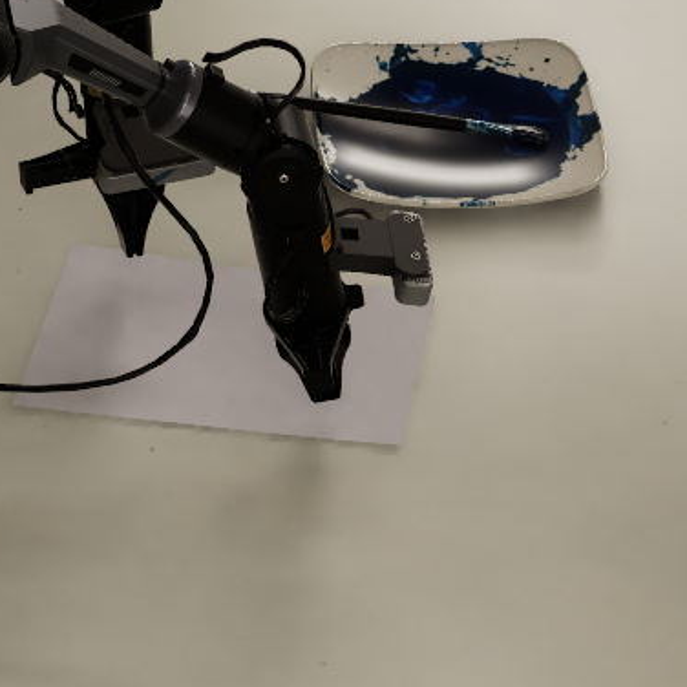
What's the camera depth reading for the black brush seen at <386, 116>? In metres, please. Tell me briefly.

About 2.93 metres from the camera.

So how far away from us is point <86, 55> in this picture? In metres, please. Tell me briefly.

2.38 metres.

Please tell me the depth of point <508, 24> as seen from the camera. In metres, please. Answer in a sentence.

The depth is 3.09 metres.

